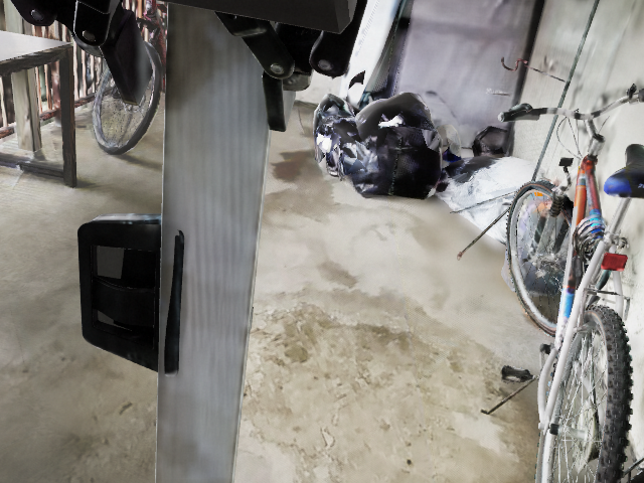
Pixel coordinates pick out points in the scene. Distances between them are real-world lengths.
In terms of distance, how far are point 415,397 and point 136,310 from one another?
182.4 cm

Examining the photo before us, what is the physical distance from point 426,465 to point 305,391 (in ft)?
1.479

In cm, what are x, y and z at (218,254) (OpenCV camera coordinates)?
(-5.4, 0.7, 31.2)

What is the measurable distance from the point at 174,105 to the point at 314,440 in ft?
5.447

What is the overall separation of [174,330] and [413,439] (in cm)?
166.9

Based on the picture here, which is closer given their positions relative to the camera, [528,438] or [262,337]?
[528,438]

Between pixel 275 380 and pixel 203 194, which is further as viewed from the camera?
pixel 275 380

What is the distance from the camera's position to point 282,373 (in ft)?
6.750

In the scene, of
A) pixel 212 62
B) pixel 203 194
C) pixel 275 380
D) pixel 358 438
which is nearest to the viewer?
pixel 212 62

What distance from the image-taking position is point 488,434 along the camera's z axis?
6.334 ft

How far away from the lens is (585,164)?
2.017 meters

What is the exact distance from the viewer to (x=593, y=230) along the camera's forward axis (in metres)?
1.681

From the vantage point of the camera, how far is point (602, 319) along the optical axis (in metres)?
1.404

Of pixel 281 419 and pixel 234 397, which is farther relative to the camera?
pixel 281 419

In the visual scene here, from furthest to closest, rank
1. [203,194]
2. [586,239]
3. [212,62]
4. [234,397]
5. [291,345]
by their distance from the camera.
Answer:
[291,345] → [586,239] → [234,397] → [203,194] → [212,62]

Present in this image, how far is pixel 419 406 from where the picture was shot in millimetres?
2008

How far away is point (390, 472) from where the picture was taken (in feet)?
5.690

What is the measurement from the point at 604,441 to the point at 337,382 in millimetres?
997

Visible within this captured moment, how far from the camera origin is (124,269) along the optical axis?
0.338 metres

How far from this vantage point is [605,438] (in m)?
1.203

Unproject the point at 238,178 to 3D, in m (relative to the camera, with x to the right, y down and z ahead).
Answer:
(-0.040, -0.030, 0.292)

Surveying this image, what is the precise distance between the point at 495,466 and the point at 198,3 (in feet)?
6.354

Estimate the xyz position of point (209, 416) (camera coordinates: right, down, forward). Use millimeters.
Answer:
(-67, 105, 361)
